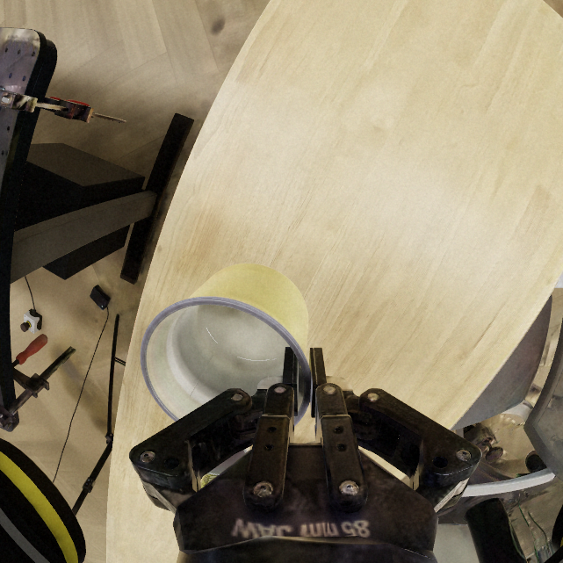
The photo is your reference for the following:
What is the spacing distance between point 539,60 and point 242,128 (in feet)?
1.29

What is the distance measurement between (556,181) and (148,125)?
109.9 centimetres

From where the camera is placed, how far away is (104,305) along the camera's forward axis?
1.16 m

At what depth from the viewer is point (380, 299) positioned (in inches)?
15.30

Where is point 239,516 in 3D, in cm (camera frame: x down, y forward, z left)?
(6.9, 8.0, 1.3)

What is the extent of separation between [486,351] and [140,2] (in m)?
1.41

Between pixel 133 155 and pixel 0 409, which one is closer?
pixel 0 409

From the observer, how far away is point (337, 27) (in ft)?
0.94

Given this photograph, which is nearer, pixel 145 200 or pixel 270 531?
pixel 270 531

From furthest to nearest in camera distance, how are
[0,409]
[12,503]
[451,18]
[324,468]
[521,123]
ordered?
[0,409] > [521,123] > [451,18] > [324,468] > [12,503]

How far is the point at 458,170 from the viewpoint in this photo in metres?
0.33

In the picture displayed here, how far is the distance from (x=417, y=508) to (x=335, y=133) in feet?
1.12

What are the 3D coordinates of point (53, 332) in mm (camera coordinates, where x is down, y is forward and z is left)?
(221, 1266, 1057)

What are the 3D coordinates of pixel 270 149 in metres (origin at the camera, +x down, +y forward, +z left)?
(-0.143, 0.341, 0.014)

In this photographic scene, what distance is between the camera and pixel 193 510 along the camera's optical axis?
0.267 feet

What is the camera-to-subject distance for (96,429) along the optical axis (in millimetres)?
1455

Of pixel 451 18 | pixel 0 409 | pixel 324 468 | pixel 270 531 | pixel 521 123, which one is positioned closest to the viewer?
pixel 270 531

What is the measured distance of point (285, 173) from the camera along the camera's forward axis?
0.35 m

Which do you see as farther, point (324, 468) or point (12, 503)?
point (324, 468)

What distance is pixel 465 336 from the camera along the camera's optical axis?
39.7 centimetres

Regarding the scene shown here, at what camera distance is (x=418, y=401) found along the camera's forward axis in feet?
1.43

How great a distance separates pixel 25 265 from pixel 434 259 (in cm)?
64.3

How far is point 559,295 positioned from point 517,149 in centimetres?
115.1
